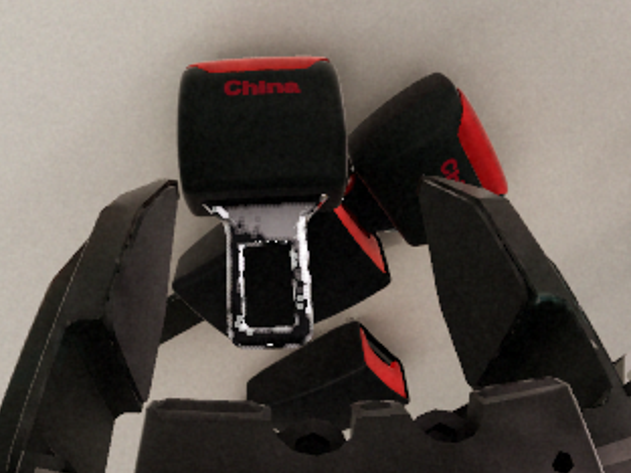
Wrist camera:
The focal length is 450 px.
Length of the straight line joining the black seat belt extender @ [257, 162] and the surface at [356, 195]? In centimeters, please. 5.3 centimeters
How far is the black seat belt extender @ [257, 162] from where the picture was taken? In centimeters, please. 11.6 centimeters
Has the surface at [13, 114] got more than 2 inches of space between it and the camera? Yes
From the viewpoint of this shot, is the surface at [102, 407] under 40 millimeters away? No
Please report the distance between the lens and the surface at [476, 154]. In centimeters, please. 14.1 centimeters
